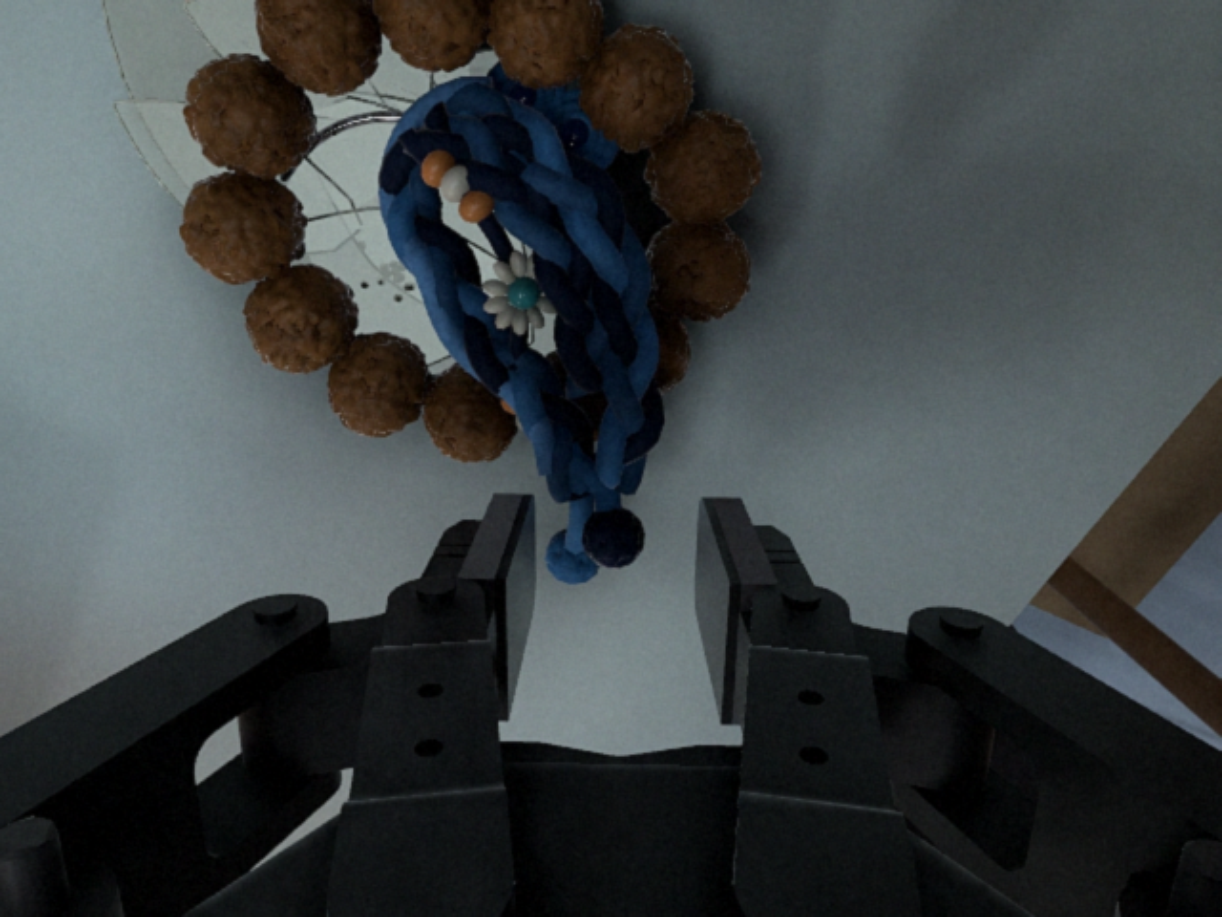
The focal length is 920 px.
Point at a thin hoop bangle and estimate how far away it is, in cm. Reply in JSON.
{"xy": [331, 132], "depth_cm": 15.8}
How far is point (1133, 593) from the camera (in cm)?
79.0
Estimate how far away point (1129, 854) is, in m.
0.084
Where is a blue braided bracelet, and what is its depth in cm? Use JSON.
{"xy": [592, 295], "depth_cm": 15.4}
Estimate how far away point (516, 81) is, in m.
0.154
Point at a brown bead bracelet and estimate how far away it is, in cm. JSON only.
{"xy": [694, 159], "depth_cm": 15.2}
